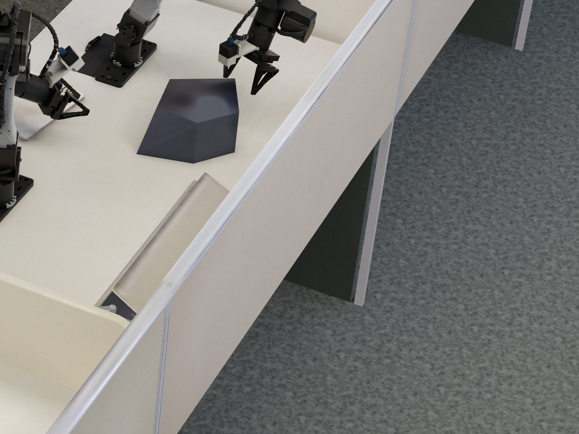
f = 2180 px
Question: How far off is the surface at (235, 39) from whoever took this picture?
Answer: Depth: 4.81 m.

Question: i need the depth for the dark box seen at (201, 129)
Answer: Roughly 4.70 m.

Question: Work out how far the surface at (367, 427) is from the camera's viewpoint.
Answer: Its depth is about 5.25 m.

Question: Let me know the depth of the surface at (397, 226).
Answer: Roughly 5.90 m from the viewpoint.

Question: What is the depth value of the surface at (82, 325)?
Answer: Roughly 4.02 m from the viewpoint.

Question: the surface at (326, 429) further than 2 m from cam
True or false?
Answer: True.

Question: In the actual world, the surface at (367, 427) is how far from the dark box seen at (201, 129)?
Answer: The distance is about 0.96 m.

